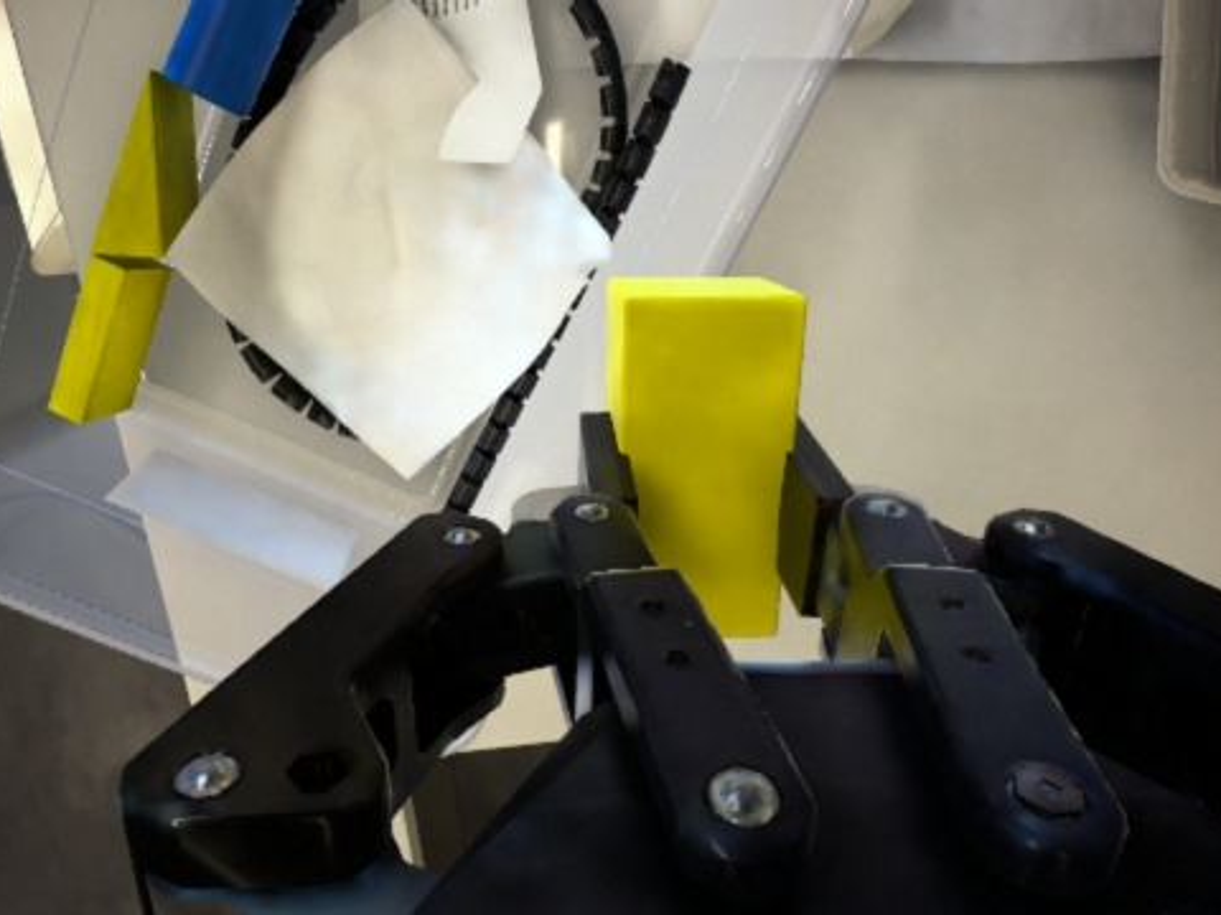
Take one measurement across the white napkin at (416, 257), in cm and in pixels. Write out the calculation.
Physical size: about 12.4 cm
Opposite edges: (271, 112), (527, 368)
Apparent size = sqrt((527 - 271)^2 + (368 - 112)^2) = 362 px
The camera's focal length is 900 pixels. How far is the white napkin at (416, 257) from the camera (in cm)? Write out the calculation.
Depth = focal length * physical size / apparent size = 900 * 12.4 / 362 = 30.8 cm
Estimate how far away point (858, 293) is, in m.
0.36
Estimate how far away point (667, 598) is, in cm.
9.9
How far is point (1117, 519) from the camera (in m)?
0.39
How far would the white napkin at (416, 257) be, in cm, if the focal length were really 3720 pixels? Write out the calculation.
Depth = focal length * physical size / apparent size = 3720 * 12.4 / 362 = 127.4 cm
